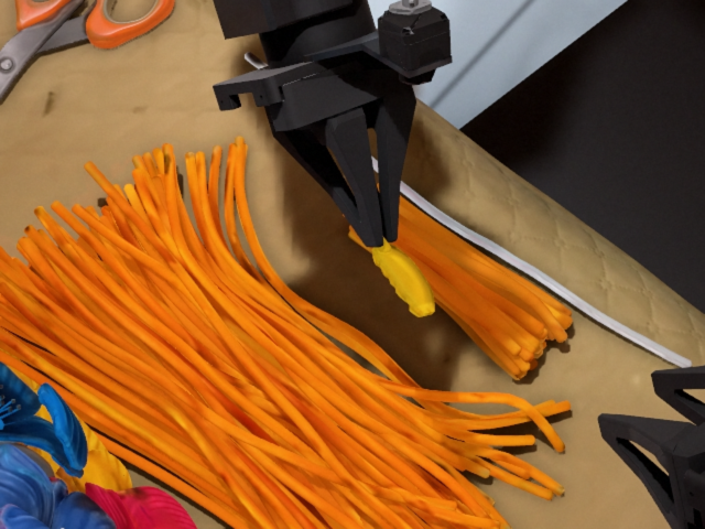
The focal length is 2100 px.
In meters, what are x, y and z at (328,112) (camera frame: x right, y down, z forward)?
(-0.011, -0.073, 1.011)

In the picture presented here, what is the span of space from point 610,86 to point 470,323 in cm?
67.9

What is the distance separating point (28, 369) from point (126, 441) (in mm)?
70

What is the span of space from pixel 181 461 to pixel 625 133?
0.773 meters

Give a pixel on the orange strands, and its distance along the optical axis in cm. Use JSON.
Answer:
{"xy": [170, 258], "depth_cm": 122.3}

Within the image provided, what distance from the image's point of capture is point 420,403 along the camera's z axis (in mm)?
1229

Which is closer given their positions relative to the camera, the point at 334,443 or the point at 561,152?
the point at 334,443

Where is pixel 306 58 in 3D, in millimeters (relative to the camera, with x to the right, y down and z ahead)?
(-22, -99, 1013)

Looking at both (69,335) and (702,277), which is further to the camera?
(702,277)

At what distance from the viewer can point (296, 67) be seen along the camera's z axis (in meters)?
1.004

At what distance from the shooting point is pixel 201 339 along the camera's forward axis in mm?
1219

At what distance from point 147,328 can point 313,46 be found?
0.249 m

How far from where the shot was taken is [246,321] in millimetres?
1203

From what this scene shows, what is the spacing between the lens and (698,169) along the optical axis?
6.027 feet

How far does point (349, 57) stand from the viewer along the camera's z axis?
1017mm

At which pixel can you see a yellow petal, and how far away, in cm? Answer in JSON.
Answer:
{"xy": [383, 258], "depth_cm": 105.7}

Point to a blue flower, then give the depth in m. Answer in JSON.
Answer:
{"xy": [12, 413], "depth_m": 1.112}

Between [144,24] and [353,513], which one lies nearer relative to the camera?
[353,513]

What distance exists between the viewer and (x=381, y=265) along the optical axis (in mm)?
1054

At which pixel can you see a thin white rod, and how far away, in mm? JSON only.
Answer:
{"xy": [596, 314], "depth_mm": 1240}

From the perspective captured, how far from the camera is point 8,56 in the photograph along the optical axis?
1308mm
